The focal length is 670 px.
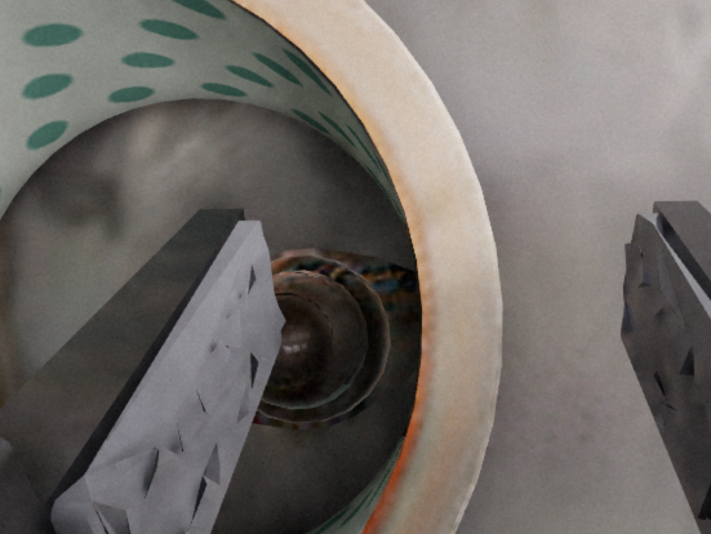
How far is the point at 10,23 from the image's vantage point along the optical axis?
0.090 m

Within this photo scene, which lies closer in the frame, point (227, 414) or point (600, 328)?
point (227, 414)

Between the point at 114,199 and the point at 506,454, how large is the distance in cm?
7.9

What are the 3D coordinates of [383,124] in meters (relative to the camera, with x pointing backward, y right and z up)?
(-0.071, 0.003, 0.015)

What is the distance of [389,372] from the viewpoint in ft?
0.364

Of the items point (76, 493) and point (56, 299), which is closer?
point (76, 493)

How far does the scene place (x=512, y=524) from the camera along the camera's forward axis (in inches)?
4.20

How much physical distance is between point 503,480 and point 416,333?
2.9cm

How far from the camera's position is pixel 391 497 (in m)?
0.067

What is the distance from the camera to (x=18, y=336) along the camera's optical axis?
0.121 metres

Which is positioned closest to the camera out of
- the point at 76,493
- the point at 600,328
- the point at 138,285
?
the point at 76,493

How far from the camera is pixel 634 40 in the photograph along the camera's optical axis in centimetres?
11.1

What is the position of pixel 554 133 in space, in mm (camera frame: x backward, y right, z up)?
(-112, 34, 23)

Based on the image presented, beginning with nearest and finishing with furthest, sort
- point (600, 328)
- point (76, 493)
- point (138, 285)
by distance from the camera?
point (76, 493)
point (138, 285)
point (600, 328)

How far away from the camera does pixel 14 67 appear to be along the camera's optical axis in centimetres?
9.9

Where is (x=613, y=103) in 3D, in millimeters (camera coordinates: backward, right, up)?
(-111, 44, 28)

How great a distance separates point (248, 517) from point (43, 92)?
72 millimetres

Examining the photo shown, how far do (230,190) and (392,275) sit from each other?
0.102ft

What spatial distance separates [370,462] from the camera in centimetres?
11.1

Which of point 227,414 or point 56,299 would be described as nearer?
point 227,414

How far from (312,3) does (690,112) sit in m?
0.071

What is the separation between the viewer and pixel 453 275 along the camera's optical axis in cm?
6.8

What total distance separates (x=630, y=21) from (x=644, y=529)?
8.6 cm
